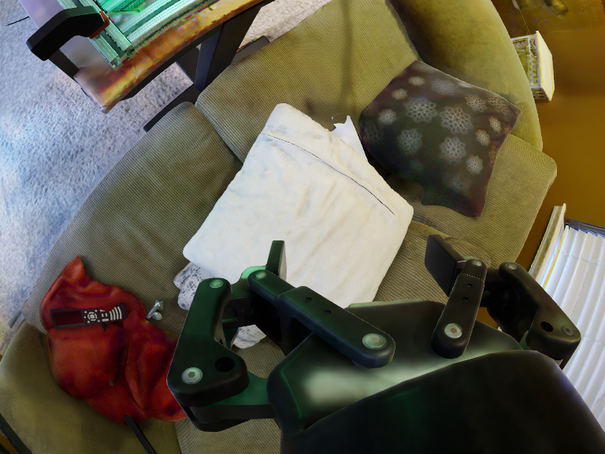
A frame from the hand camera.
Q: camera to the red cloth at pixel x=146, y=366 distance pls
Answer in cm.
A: Around 56.5 centimetres
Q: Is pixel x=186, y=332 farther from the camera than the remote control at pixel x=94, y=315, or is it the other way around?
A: The remote control at pixel x=94, y=315
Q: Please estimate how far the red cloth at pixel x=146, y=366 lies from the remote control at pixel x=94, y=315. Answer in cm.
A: Around 19.0 centimetres
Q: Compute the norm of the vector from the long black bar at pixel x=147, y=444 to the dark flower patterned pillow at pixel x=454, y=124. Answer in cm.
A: Around 124.0 centimetres
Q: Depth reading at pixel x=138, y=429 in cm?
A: Around 49.6 centimetres
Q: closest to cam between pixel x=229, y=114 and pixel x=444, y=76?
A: Pixel x=229, y=114
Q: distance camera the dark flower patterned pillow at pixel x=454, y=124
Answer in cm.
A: Around 65.7 centimetres
